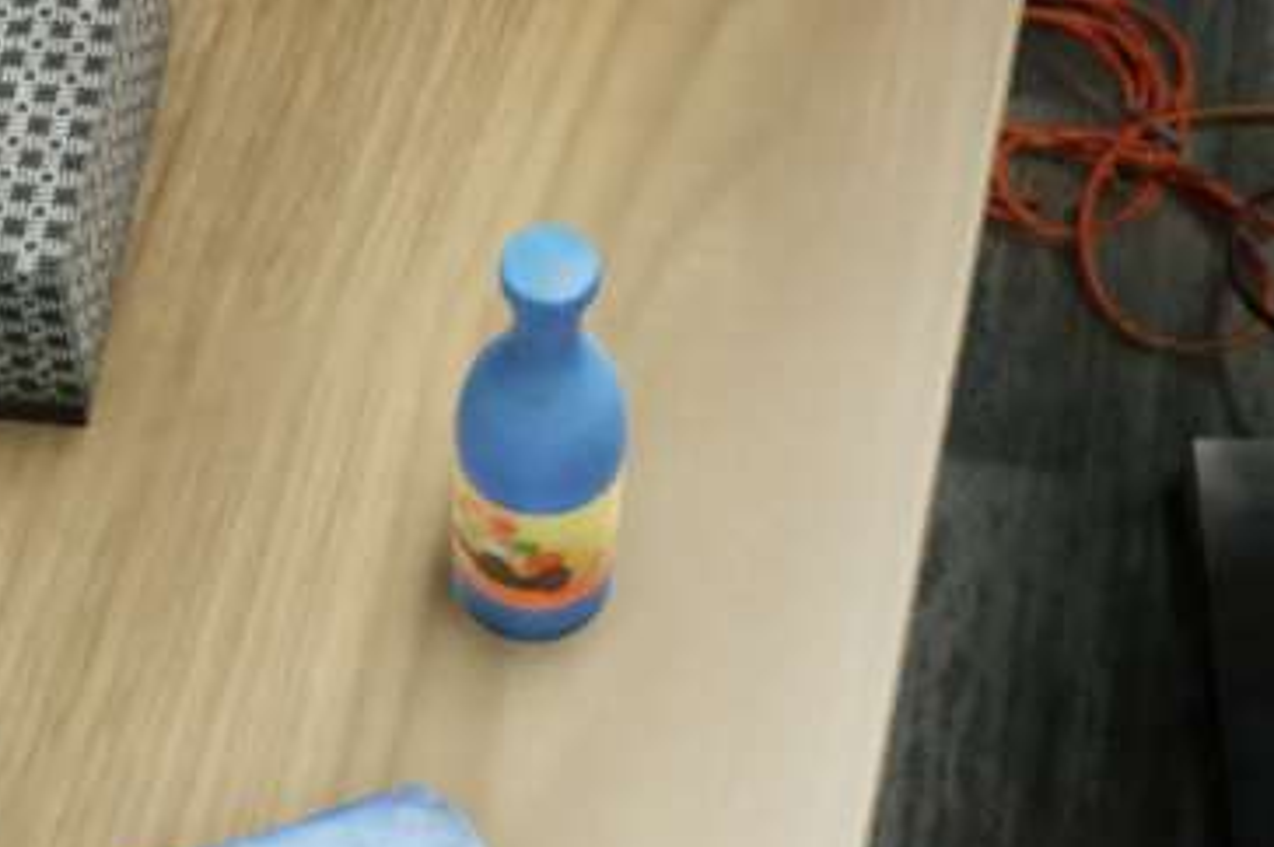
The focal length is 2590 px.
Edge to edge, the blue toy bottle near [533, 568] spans 1.2 inches.
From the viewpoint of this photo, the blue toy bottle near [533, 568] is 19.8 inches away.
